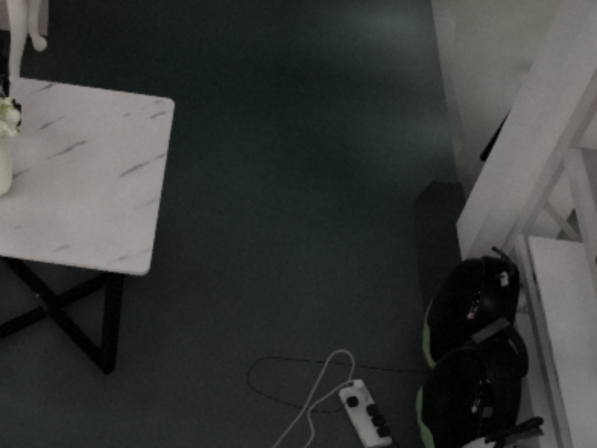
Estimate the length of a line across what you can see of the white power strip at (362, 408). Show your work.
Physical size ≈ 23.1 cm
Edges: (351, 385), (381, 446)
Size in the image = √((381 − 351)² + (446 − 385)²) = 68 px
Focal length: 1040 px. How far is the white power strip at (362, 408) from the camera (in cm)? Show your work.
Distance from the camera = focal length × physical size / size in the image = 1040 × 23.1 / 68 = 353.3 cm
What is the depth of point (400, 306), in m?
3.829
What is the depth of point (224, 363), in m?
3.581
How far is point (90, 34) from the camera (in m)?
4.729
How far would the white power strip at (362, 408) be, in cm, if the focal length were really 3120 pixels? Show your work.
Distance from the camera = focal length × physical size / size in the image = 3120 × 23.1 / 68 = 1059.9 cm
